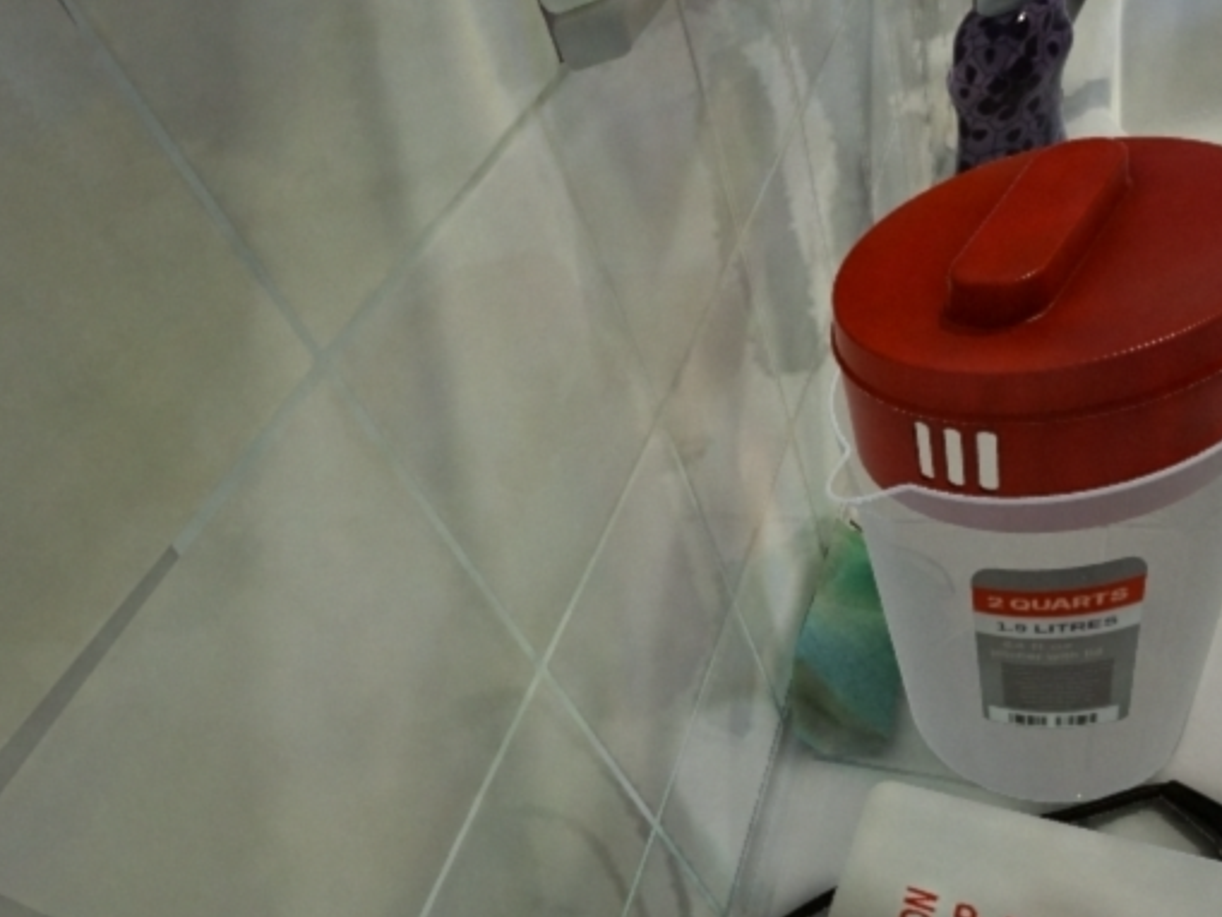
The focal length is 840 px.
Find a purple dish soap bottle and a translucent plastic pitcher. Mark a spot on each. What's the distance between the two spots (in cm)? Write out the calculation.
Purple dish soap bottle: pixel (1007, 39), depth ≈ 43.6 cm
Translucent plastic pitcher: pixel (1062, 598), depth ≈ 27.4 cm
Gap in the image plane ≈ 29.4 cm
Depth gap = 43.6 − 27.4 = 16.2 cm
Straight-line distance = √(gap in the image plane² + depth gap²) = √(29.4² + 16.2²) = 33.6 cm
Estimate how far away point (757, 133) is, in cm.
36.7
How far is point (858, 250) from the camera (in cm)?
29.0
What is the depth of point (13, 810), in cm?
12.6
